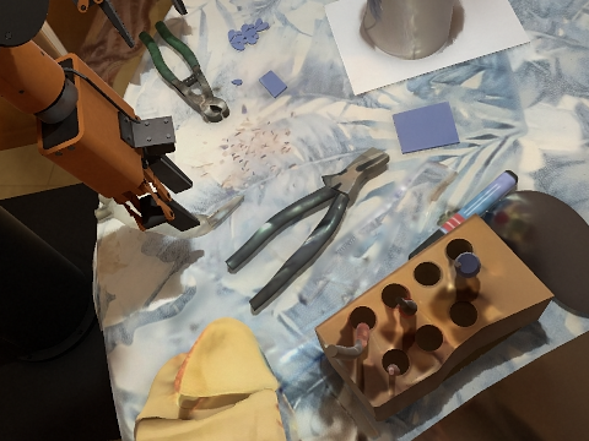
Prompt: the point at (392, 317) further from lens than the large purple square tile at pixel (420, 129)
Format: JSON
Response: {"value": false}

Prompt: the point at (86, 249) further from lens than the black handled cutting pliers at pixel (363, 167)
Format: JSON
Response: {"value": true}

Prompt: the white sheet at pixel (466, 36) further from lens than the point at (508, 275)
Format: JSON
Response: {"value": true}

